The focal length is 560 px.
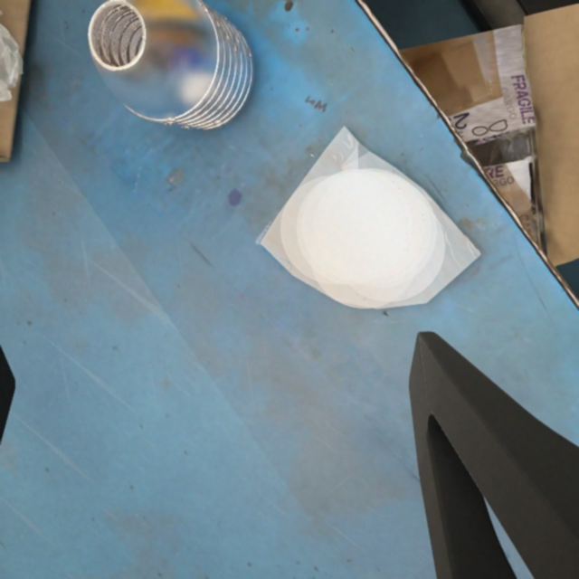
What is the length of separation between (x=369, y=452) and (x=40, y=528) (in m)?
0.294

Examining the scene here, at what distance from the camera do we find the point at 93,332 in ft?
1.376

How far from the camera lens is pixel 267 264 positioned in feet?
1.215

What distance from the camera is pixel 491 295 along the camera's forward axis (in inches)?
13.11

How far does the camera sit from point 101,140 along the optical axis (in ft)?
1.277

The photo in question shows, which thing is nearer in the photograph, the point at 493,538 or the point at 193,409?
the point at 493,538

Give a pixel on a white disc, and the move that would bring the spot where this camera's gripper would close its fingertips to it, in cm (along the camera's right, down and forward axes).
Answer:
(339, 236), offset (4.5, -4.5, 23.4)

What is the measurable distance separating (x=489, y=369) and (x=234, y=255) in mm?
177

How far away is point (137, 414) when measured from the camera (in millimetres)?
421

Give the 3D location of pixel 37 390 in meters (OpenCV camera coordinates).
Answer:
(-0.200, 0.080, 0.444)

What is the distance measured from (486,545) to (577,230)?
393 mm

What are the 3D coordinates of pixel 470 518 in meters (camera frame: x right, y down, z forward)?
(0.028, 0.036, 0.087)

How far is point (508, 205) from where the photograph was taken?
0.323 m

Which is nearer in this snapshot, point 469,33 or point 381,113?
point 381,113

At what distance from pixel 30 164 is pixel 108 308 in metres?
0.119

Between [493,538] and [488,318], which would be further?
[488,318]

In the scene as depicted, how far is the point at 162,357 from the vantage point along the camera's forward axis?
1.332ft

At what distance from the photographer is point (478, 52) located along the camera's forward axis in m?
0.468
